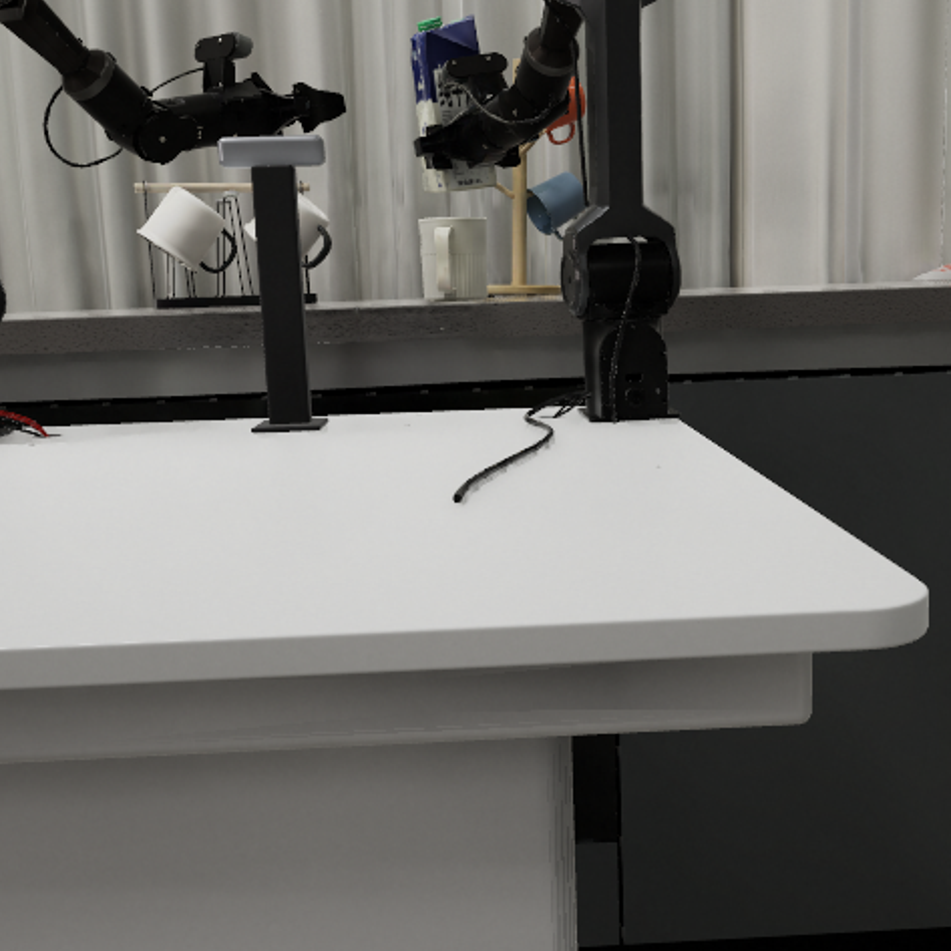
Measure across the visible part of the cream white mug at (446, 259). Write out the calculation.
True span ≈ 7.7 cm
Edges: (422, 260), (486, 258)
Span in the image = √((486 − 422)² + (260 − 258)²) = 64 px
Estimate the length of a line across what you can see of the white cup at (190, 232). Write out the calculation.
True span ≈ 12.3 cm
Edges: (156, 207), (230, 263)
Span in the image = √((230 − 156)² + (263 − 207)²) = 93 px
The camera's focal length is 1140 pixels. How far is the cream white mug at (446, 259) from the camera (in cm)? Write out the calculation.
Depth = focal length × true span ÷ span in the image = 1140 × 7.7 ÷ 64 = 137.2 cm
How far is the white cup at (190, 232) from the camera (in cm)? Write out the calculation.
Depth = focal length × true span ÷ span in the image = 1140 × 12.3 ÷ 93 = 150.8 cm
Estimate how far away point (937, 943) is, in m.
1.43
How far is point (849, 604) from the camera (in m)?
0.42
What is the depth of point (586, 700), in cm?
45.4
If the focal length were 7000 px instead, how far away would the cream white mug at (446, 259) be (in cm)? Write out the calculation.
Depth = focal length × true span ÷ span in the image = 7000 × 7.7 ÷ 64 = 842.2 cm
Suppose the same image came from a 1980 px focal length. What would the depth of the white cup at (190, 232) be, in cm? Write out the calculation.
Depth = focal length × true span ÷ span in the image = 1980 × 12.3 ÷ 93 = 261.9 cm
